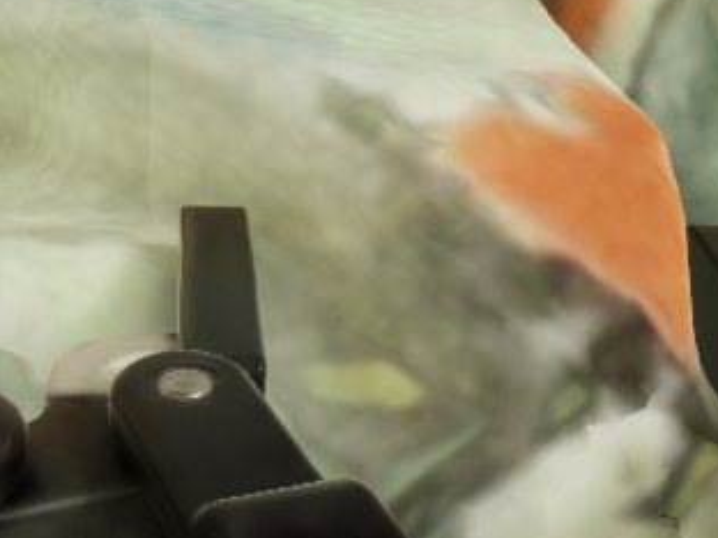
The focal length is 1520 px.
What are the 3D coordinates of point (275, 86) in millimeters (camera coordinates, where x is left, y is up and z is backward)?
(9, 20, -166)

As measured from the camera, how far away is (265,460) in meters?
0.111

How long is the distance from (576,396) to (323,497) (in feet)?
0.165

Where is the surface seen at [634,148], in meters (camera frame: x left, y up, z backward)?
(-0.029, 0.013, -0.161)

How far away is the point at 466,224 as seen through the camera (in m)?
0.154

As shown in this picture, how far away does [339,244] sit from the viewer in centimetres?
16.3

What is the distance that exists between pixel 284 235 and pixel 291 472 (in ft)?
0.198

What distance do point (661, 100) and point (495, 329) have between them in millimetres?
55

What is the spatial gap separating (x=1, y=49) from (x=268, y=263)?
0.050m

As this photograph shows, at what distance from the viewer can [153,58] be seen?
17.2 centimetres

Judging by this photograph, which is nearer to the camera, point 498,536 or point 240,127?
point 498,536

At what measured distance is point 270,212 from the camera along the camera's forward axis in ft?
0.554

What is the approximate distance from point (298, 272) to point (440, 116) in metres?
0.023

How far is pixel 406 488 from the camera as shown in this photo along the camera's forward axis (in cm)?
15.0

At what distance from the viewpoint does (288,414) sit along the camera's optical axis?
15.8 cm

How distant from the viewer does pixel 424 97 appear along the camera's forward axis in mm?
160

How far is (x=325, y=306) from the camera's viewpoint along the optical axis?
0.162 metres

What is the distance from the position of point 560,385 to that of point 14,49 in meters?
0.085

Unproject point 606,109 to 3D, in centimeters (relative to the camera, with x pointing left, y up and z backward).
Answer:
(-2.6, 1.7, -16.5)
